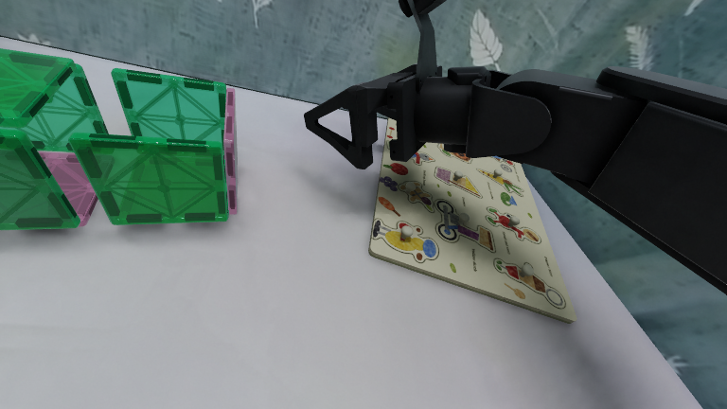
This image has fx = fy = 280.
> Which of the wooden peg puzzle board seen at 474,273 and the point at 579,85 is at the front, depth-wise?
the point at 579,85
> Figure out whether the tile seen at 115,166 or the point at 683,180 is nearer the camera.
the point at 683,180
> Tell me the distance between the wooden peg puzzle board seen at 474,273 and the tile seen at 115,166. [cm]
28.2 cm
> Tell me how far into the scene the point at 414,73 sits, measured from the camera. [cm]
24.0 cm
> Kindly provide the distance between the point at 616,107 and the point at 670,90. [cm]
2.4 cm
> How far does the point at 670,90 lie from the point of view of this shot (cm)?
15.3 cm
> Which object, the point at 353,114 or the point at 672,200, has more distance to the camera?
the point at 353,114
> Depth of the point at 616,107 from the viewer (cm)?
17.4 cm
